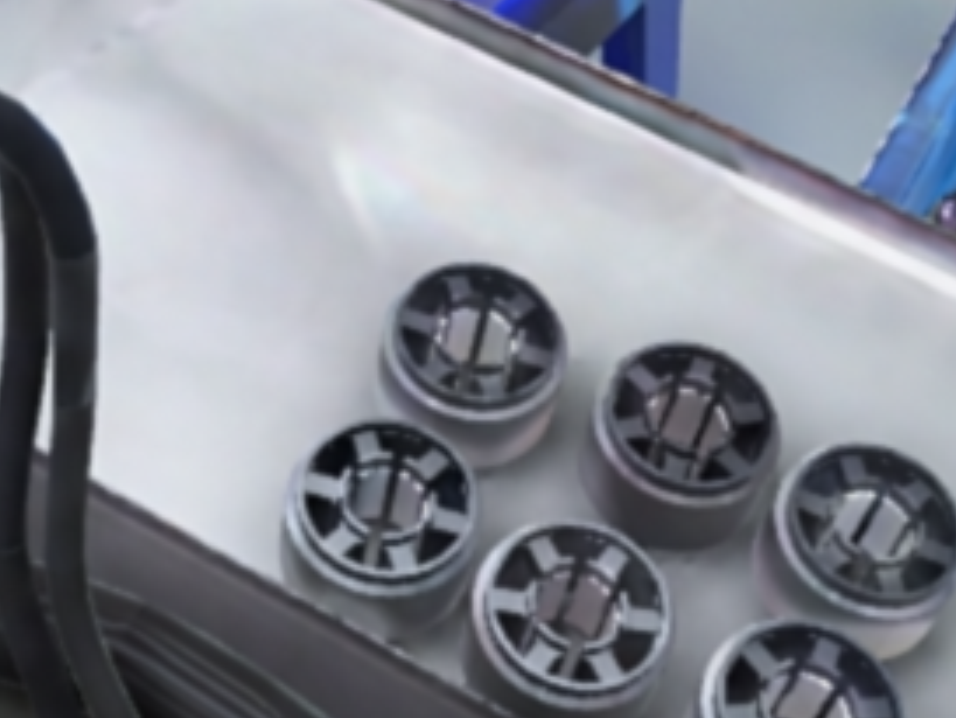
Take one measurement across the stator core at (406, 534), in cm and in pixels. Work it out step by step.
Real size ≈ 3.6 cm
Endpoints: (291, 477), (472, 567)
Apparent size = √((472 − 291)² + (567 − 477)²) = 202 px
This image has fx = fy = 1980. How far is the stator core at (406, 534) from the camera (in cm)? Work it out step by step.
Distance from the camera = focal length × real size / apparent size = 1980 × 3.6 / 202 = 35.3 cm
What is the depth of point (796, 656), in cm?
35.1
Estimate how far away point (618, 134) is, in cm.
44.3
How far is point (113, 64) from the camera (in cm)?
44.0
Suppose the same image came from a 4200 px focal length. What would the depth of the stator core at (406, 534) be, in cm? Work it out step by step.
Distance from the camera = focal length × real size / apparent size = 4200 × 3.6 / 202 = 74.9 cm
